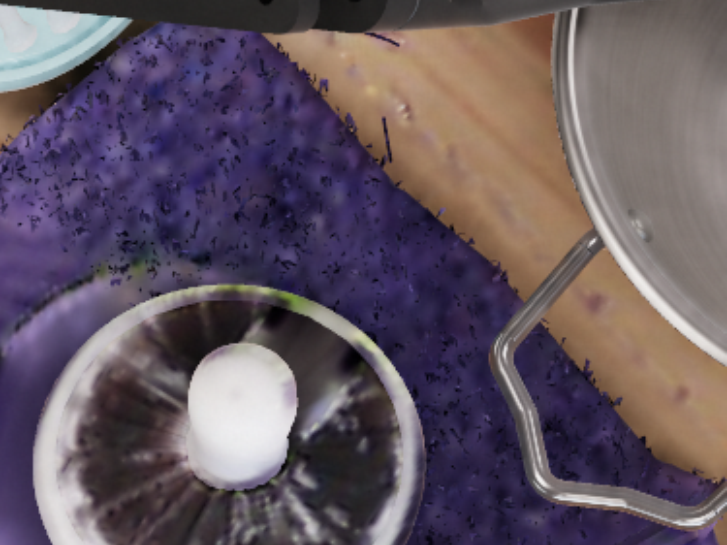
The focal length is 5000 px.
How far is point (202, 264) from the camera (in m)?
0.635
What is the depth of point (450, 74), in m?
0.657
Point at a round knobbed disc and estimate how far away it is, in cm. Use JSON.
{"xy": [179, 483], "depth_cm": 60.5}
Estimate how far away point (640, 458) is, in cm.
62.1
